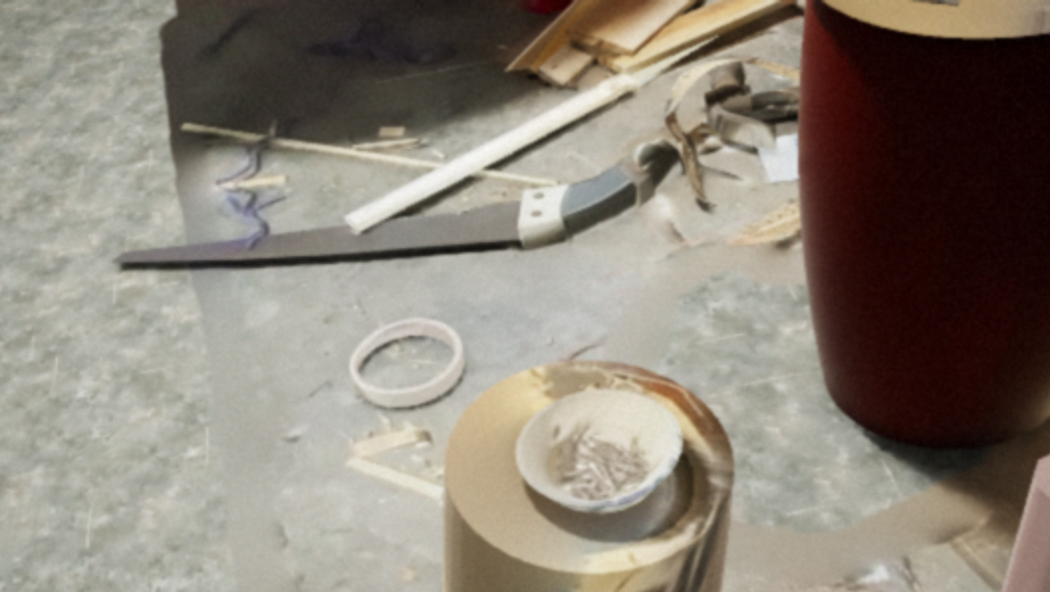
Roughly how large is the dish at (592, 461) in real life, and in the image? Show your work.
Physical span ≈ 8.2 cm
Opposite edges: (516, 450), (680, 450)
Span in pixels = 680 - 516 = 164 px
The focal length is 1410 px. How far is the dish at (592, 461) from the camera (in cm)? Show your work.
Distance from the camera = focal length * physical span / span in pixels = 1410 * 8.2 / 164 = 70.5 cm
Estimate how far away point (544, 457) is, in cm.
72.8
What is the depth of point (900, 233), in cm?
83.4
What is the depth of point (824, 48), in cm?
81.3
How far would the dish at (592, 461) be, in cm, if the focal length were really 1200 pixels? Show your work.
Distance from the camera = focal length * physical span / span in pixels = 1200 * 8.2 / 164 = 60.0 cm
